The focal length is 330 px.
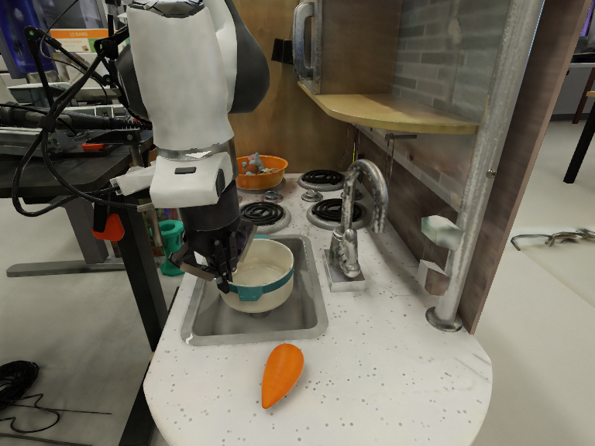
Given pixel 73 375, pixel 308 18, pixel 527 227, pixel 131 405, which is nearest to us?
pixel 308 18

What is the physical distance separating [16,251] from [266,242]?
1.736 m

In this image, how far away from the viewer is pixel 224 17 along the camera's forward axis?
1.360 ft

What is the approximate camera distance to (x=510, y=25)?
0.871 ft

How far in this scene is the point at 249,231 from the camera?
0.463 m

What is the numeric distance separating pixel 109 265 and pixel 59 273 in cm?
21.9

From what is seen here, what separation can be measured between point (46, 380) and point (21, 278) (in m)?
0.683

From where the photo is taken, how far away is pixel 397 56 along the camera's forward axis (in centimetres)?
52.1

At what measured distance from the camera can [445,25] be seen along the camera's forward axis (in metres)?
0.378

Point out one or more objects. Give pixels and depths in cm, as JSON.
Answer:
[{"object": "faucet", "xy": [382, 203], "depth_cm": 36.9}, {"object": "microwave door", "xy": [313, 11], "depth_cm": 50.9}, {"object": "orange carrot toy", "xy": [288, 356], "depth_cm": 33.6}, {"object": "tap lever", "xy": [348, 245], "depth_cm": 42.4}]

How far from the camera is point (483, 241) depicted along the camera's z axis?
0.366m

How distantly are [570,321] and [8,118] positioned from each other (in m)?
1.723

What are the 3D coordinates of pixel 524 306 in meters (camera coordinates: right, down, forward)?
(0.874, 0.320, 1.253)

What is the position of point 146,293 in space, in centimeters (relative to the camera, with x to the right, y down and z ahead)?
(-41.0, 19.0, 88.2)

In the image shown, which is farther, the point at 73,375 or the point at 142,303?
the point at 73,375

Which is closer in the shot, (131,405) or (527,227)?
(131,405)

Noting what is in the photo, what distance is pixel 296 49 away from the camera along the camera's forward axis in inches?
20.95

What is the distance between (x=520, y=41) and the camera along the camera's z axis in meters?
0.265
